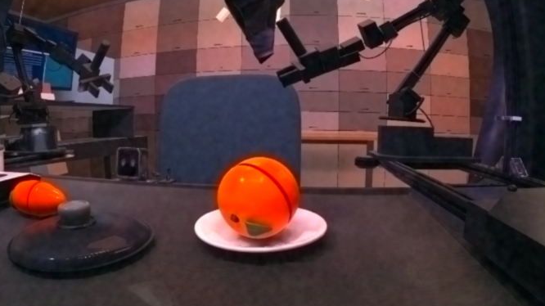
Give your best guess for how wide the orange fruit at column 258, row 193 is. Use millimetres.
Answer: 53 millimeters
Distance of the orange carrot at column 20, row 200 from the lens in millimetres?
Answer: 217 millimeters
